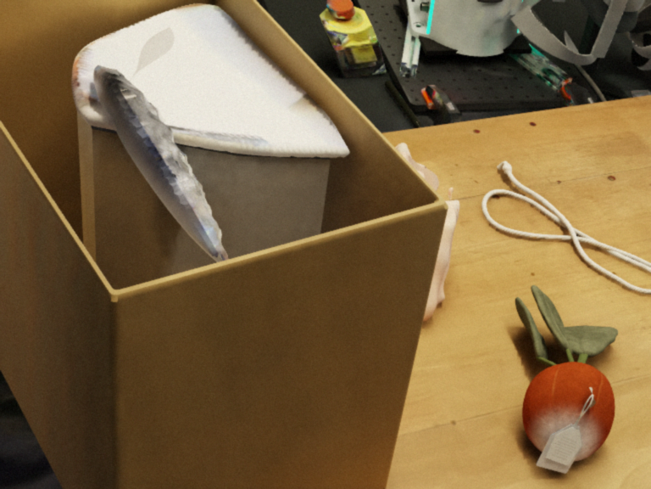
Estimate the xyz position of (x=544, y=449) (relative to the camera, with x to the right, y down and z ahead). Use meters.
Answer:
(0.192, 0.180, 1.002)

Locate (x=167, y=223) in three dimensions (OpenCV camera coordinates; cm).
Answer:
(-12.0, -1.6, 86.5)

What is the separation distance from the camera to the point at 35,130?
1063 millimetres

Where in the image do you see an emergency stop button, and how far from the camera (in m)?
(356, 34), 1.727 m

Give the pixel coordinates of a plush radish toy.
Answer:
(584, 404)

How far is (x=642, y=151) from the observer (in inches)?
56.57

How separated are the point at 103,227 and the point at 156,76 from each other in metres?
0.129

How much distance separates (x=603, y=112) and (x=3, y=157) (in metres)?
0.911

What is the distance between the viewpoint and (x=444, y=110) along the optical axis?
1.641m

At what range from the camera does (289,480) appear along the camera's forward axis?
35.71 inches

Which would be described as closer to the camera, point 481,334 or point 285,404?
point 285,404

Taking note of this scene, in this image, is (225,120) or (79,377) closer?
(79,377)

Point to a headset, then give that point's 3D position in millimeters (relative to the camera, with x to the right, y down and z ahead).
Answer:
(601, 12), at (415, -349, 1718)

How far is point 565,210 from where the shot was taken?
1.327m

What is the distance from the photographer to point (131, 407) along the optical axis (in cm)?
75.7

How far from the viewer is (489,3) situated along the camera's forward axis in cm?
172.5

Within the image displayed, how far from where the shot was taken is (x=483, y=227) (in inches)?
50.58

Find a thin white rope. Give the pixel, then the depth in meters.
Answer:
(584, 239), 1.274 meters

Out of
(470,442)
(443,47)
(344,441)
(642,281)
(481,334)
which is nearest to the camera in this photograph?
(344,441)

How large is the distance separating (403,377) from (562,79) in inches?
38.44

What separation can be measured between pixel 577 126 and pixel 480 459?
587 mm
